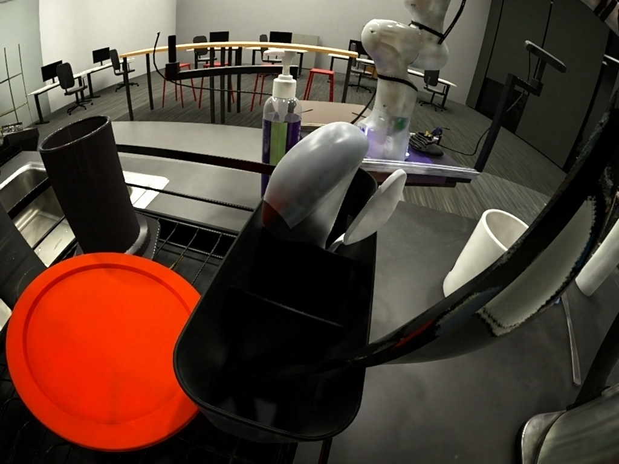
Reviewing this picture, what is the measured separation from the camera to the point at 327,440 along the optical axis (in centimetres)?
7.5

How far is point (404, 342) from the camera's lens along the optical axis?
0.03 metres

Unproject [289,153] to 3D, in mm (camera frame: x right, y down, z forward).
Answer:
(-6, -22, 73)

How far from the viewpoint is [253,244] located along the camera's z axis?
0.13 metres

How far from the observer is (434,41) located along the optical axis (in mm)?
491

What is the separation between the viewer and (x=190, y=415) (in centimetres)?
11.4

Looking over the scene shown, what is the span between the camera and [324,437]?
56 millimetres

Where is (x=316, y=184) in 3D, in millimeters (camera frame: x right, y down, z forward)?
(2, -12, 70)

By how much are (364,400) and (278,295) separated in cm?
12.4

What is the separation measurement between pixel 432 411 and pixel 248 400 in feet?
0.54

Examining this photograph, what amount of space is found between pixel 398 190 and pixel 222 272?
7.0 centimetres

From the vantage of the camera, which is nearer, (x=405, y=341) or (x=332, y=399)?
(x=405, y=341)

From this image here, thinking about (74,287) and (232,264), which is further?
(74,287)

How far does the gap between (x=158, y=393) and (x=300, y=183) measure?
0.14m

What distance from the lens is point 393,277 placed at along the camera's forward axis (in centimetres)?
30.6

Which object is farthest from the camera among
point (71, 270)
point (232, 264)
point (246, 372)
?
point (71, 270)

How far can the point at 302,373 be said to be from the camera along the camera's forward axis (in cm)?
8.6
